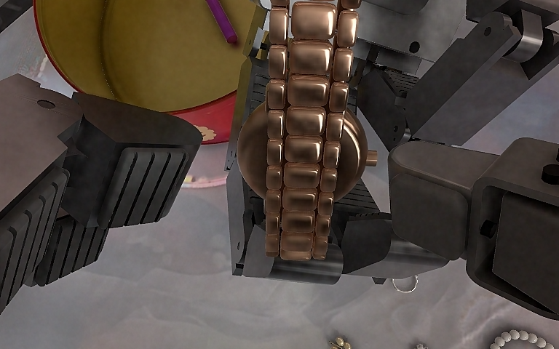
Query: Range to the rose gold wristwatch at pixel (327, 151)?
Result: 9.0 cm.
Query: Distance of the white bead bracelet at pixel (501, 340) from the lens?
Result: 30.0 cm.
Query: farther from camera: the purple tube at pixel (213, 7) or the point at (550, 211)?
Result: The purple tube at pixel (213, 7).
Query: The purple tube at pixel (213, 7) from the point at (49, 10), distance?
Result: 15.0 cm.
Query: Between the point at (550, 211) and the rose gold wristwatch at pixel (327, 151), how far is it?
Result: 4.4 cm.
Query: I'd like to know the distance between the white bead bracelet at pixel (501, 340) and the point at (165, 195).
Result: 30.6 cm.
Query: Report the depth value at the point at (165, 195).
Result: 9.2 cm.
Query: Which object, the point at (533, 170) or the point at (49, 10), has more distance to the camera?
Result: The point at (49, 10).
